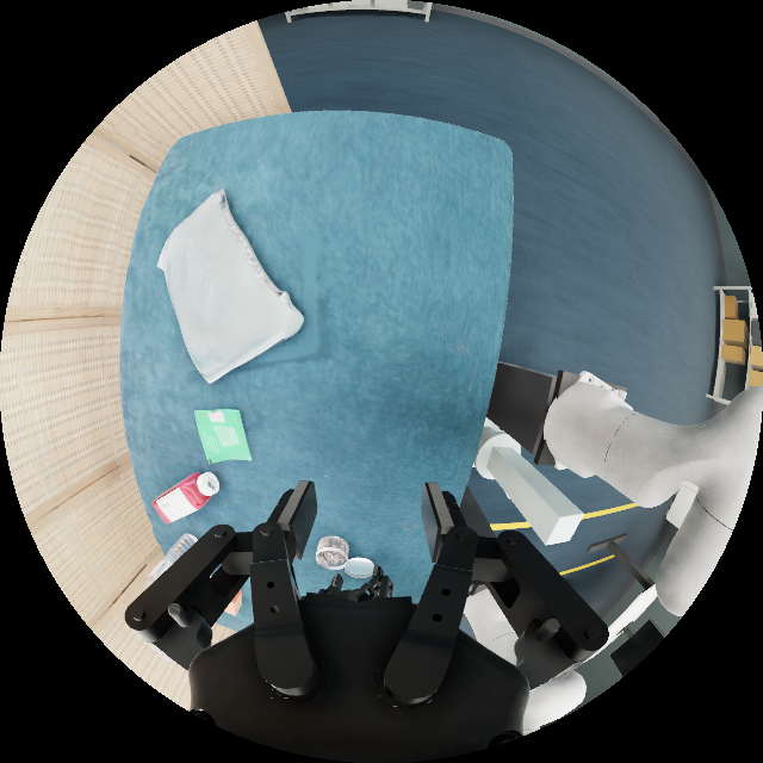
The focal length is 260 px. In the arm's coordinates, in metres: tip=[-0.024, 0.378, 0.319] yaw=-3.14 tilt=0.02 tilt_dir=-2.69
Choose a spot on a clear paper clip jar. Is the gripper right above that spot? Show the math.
Clear paper clip jar: pixel (336, 544)
Where the gripper would land: (373, 392)
Gap right in the image ≈ -0.067 m
Gap up in the image ≈ -0.275 m
Image right, in the arm's axes = (cos(yaw), sin(yaw)) = (cos(-3.14), sin(-3.14)) = (-1.000, -0.002)
Image up, in the arm's axes = (-sin(yaw), cos(yaw)) = (0.002, -1.000)
Move = gap right × image right + gap up × image up = -0.067 × (-1.000, -0.002) + (-0.275) × (0.002, -1.000) = (0.066, 0.275) m
Goal = tip + move = (-0.024, 0.378) + (0.066, 0.275) = (0.042, 0.653) m
Distance to move = √(0.066² + 0.275²) = 0.283 m
Lined up (within 0.02 m)? 0.283 ≥ 0.02, so no
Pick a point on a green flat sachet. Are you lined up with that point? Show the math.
Green flat sachet: pixel (221, 428)
Where the gripper would land: (373, 392)
Gap right in the image ≈ -0.255 m
Gap up in the image ≈ -0.063 m
Image right, in the arm's axes = (cos(yaw), sin(yaw)) = (cos(-3.14), sin(-3.14)) = (-1.000, -0.002)
Image up, in the arm's axes = (-sin(yaw), cos(yaw)) = (0.002, -1.000)
Move = gap right × image right + gap up × image up = -0.255 × (-1.000, -0.002) + (-0.063) × (0.002, -1.000) = (0.255, 0.064) m
Goal = tip + move = (-0.024, 0.378) + (0.255, 0.064) = (0.231, 0.442) m
Distance to move = √(0.255² + 0.064²) = 0.263 m
Lined up (within 0.02 m)? 0.263 ≥ 0.02, so no
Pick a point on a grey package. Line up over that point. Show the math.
Grey package: pixel (239, 318)
Where the gripper would land: (373, 392)
Gap right in the image ≈ -0.193 m
Gap up in the image ≈ 0.110 m
Image right, in the arm's axes = (cos(yaw), sin(yaw)) = (cos(-3.14), sin(-3.14)) = (-1.000, -0.002)
Image up, in the arm's axes = (-sin(yaw), cos(yaw)) = (0.002, -1.000)
Move = gap right × image right + gap up × image up = -0.193 × (-1.000, -0.002) + 0.110 × (0.002, -1.000) = (0.193, -0.110) m
Goal = tip + move = (-0.024, 0.378) + (0.193, -0.110) = (0.169, 0.268) m
Distance to move = √(0.193² + (-0.110)²) = 0.222 m
Lined up already (within 0.02 m)? 0.222 ≥ 0.02, so no
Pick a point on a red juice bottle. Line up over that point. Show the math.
Red juice bottle: pixel (183, 501)
Where the gripper would land: (373, 392)
Gap right in the image ≈ -0.349 m
Gap up in the image ≈ -0.195 m
Image right, in the arm's axes = (cos(yaw), sin(yaw)) = (cos(-3.14), sin(-3.14)) = (-1.000, -0.002)
Image up, in the arm's axes = (-sin(yaw), cos(yaw)) = (0.002, -1.000)
Move = gap right × image right + gap up × image up = -0.349 × (-1.000, -0.002) + (-0.195) × (0.002, -1.000) = (0.349, 0.196) m
Goal = tip + move = (-0.024, 0.378) + (0.349, 0.196) = (0.325, 0.574) m
Distance to move = √(0.349² + 0.196²) = 0.400 m
Lined up already (within 0.02 m)? 0.400 ≥ 0.02, so no
